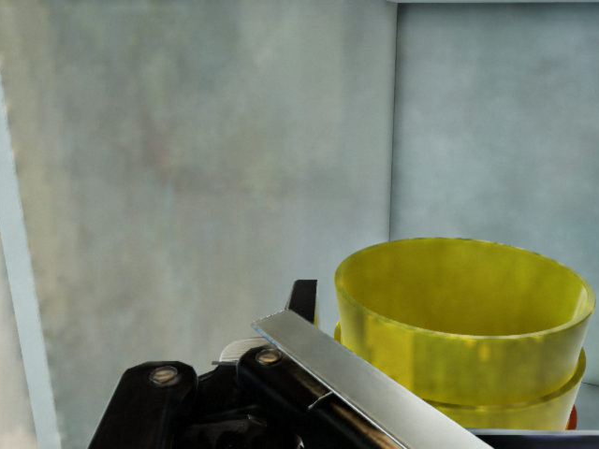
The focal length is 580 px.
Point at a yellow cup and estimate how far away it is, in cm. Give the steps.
Position in the image: (427, 343)
Edge pixels: (337, 307), (585, 335)
Size in the image = √((585 - 337)² + (335 - 307)²) = 250 px
Actual size ≈ 6.7 cm
Depth = focal length · actual size / size in the image = 580 · 6.7 / 250 = 15.5 cm
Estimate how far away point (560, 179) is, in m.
0.351
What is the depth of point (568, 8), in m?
0.324
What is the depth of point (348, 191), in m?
0.322
